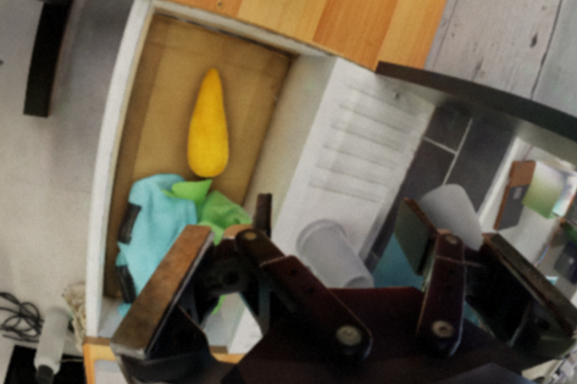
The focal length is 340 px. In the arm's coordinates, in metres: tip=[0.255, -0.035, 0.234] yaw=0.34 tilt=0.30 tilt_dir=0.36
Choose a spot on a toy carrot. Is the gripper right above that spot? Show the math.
Toy carrot: at (207, 127)
Going straight down, the gripper lands at: (246, 119)
Offset right in the picture ≈ -0.045 m
Offset up in the picture ≈ 0.003 m
Picture right, in the arm's axes = (cos(yaw), sin(yaw)) = (cos(0.34), sin(0.34)) = (0.943, 0.333)
Picture up, in the arm's axes = (-sin(yaw), cos(yaw)) = (-0.333, 0.943)
Move = offset right · picture right + offset up · picture up = -0.045 · (0.943, 0.333) + 0.003 · (-0.333, 0.943) = (-0.043, -0.012) m
New position = tip + move = (0.255, -0.035) + (-0.043, -0.012) = (0.212, -0.047) m
Length of the move = √((-0.043)² + (-0.012)²) = 0.045 m
Lined up (within 0.02 m)? 0.045 ≥ 0.02, so no
